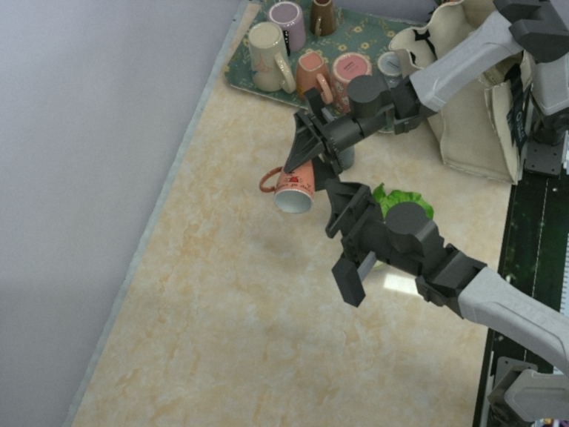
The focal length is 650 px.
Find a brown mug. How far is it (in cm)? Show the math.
Pixel: (321, 20)
Endpoints: (309, 18), (336, 18)
Size in the image = 336 - 309 = 27 px
Physical size ≈ 6.5 cm
Distance from the camera = focal length · physical size / size in the image = 650 · 6.5 / 27 = 156.5 cm
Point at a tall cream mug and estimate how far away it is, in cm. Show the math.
Pixel: (264, 37)
Endpoints: (259, 23), (276, 90)
Size in the image = √((276 - 259)² + (90 - 23)²) = 69 px
Physical size ≈ 15.9 cm
Distance from the camera = focal length · physical size / size in the image = 650 · 15.9 / 69 = 149.8 cm
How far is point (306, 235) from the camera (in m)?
1.351
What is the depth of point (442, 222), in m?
1.340
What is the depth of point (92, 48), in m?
1.043
